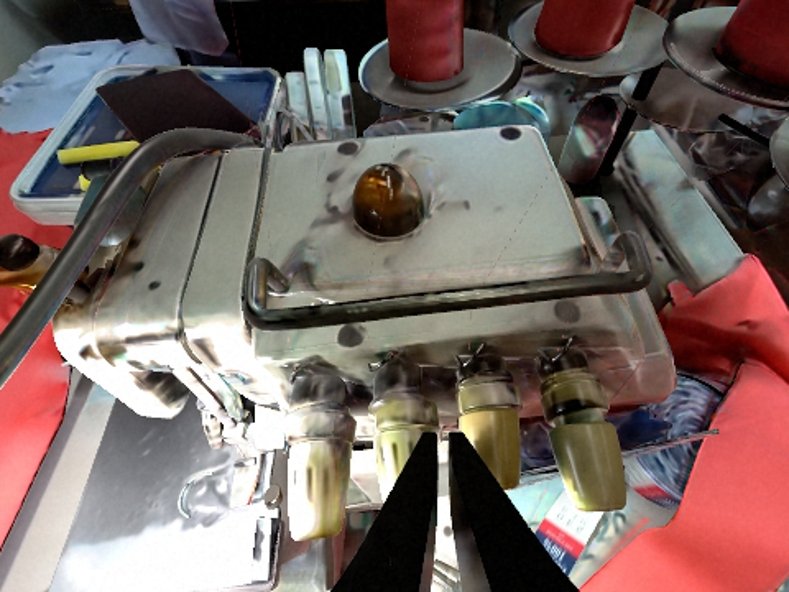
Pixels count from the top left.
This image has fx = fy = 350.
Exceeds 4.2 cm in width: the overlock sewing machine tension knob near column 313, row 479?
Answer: no
